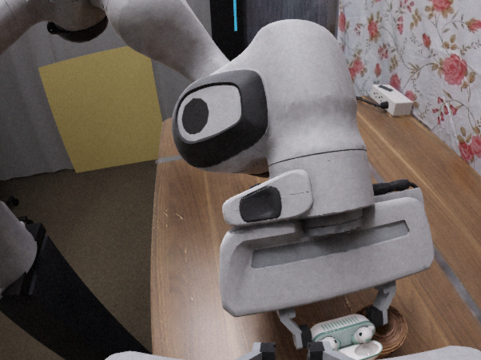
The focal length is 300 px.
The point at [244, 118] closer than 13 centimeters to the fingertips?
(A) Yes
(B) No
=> B
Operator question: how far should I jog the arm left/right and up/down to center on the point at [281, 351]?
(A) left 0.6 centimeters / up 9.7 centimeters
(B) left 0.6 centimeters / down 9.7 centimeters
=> B
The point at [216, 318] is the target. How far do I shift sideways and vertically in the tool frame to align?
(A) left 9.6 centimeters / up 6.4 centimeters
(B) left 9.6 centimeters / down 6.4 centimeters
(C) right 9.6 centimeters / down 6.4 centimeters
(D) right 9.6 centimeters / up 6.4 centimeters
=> B
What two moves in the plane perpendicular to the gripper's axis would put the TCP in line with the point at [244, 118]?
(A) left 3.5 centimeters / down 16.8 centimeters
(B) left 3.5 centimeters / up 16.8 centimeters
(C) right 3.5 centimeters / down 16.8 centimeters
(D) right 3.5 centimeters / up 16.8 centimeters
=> B
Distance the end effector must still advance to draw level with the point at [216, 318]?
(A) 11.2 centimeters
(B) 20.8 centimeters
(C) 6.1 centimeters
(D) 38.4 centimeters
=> B
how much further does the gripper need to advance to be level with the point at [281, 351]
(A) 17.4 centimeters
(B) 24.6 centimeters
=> A
